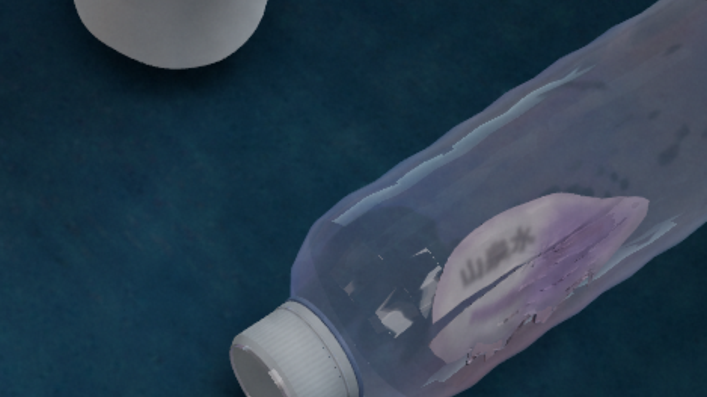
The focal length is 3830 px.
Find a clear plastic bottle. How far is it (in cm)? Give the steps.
Pixel: (563, 212)
Edges: (473, 116), (592, 300)
Size in pixels = sqrt((592 - 473)**2 + (300 - 116)**2) = 219 px
True size ~ 5.5 cm
Distance from the camera = focal length * true size / size in pixels = 3830 * 5.5 / 219 = 96.2 cm
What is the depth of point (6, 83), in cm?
103.8
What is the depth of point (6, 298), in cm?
100.2
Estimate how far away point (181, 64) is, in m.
1.019
